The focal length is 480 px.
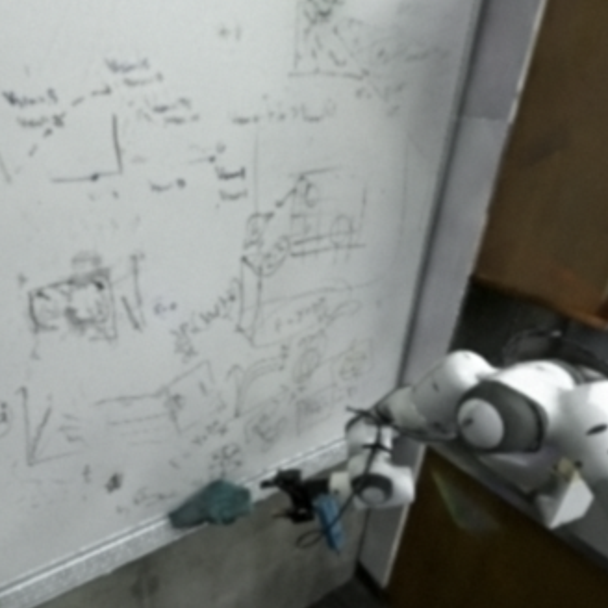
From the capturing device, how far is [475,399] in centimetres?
64.8

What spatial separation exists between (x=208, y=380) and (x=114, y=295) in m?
0.30

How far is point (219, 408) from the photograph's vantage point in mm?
1085

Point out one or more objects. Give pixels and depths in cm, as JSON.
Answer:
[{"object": "marker sketch", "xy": [86, 278], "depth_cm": 80.1}]

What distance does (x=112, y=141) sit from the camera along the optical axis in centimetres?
76.5

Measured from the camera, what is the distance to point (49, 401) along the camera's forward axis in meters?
0.82

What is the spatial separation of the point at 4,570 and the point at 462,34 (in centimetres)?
148.2

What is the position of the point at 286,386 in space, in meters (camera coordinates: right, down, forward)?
(-0.051, 0.226, 1.201)

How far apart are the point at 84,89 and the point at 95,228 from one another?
0.645ft

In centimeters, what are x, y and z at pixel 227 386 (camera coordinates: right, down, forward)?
(-18.1, 20.3, 107.7)

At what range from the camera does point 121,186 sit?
793 millimetres

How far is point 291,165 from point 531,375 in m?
0.59

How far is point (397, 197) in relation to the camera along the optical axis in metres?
1.22

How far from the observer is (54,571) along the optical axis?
937 mm

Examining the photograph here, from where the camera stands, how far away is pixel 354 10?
966 millimetres
